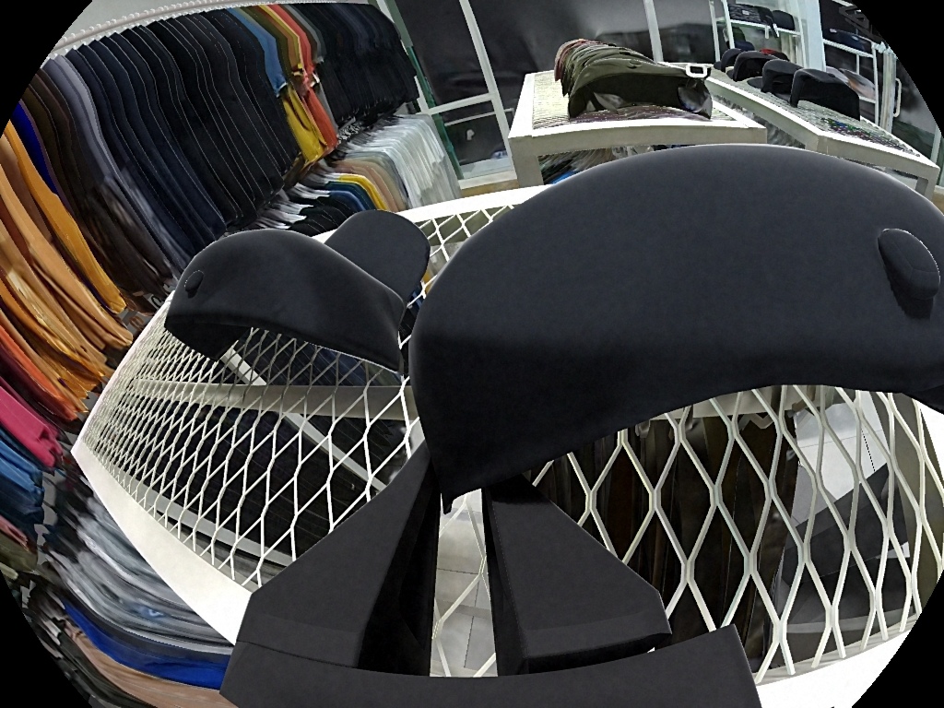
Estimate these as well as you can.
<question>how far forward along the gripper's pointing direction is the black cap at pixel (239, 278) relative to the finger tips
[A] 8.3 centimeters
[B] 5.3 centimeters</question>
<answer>[A]</answer>
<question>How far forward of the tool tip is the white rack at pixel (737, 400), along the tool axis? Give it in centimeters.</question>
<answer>1.8 centimeters</answer>
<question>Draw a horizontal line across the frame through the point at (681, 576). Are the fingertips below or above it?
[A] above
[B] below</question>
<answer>[A]</answer>
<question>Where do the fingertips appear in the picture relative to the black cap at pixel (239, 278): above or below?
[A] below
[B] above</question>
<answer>[A]</answer>
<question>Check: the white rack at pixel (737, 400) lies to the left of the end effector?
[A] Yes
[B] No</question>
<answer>[B]</answer>
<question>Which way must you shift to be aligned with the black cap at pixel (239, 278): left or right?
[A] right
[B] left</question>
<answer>[B]</answer>
